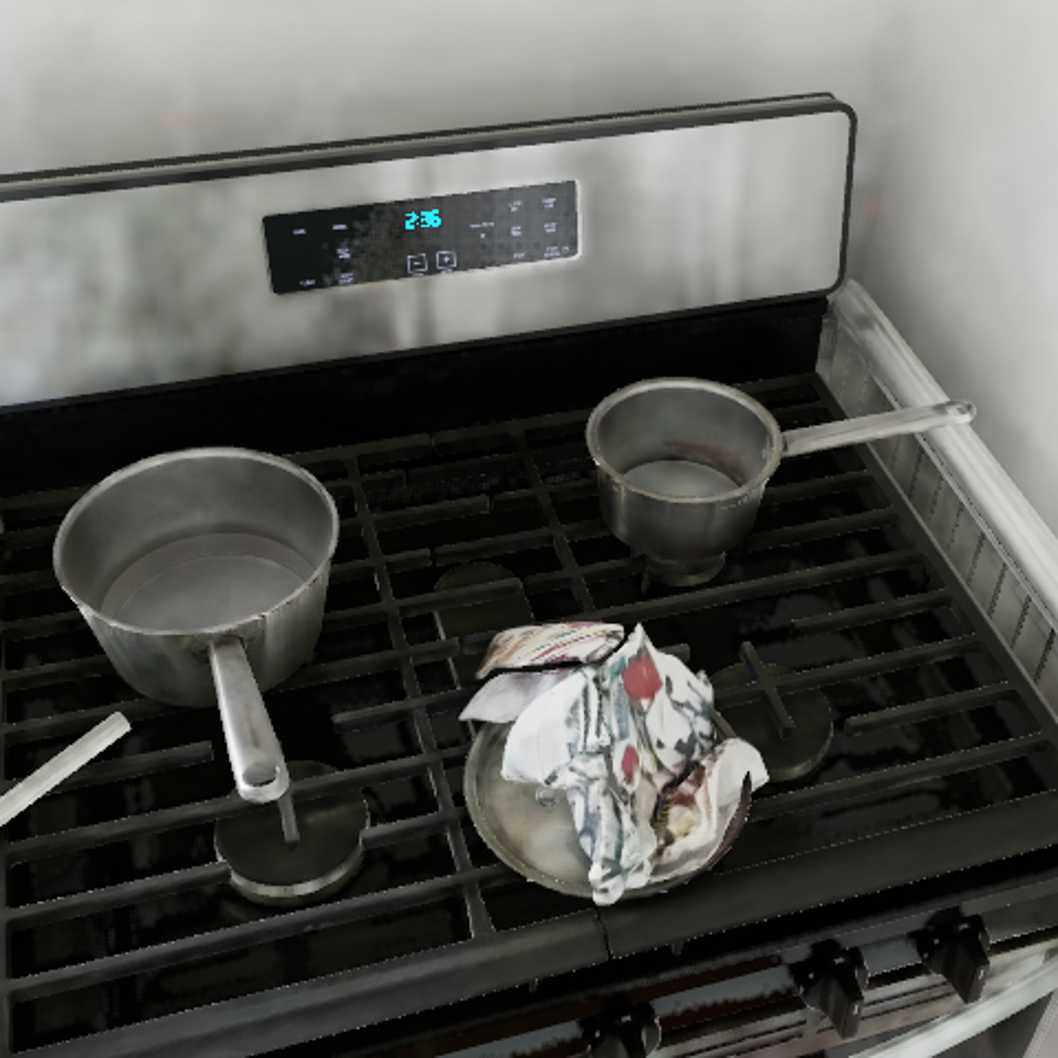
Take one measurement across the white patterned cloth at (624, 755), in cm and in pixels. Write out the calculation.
Actual size ≈ 15.5 cm
Edge pixels: (562, 670), (704, 863)
Size in the image = sqrt((704 - 562)^2 + (863 - 670)^2) = 240 px
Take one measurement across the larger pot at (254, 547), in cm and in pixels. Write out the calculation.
Actual size ≈ 17.9 cm
Edge pixels: (59, 585), (317, 639)
Size in the image = sqrt((317 - 59)^2 + (639 - 585)^2) = 264 px
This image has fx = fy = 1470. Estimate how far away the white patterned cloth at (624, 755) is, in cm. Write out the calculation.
Distance from the camera = focal length * actual size / size in the image = 1470 * 15.5 / 240 = 94.9 cm
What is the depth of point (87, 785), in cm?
100.2
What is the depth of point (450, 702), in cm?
106.2
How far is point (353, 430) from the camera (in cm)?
130.4
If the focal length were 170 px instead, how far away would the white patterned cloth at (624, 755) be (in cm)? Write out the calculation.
Distance from the camera = focal length * actual size / size in the image = 170 * 15.5 / 240 = 11.0 cm
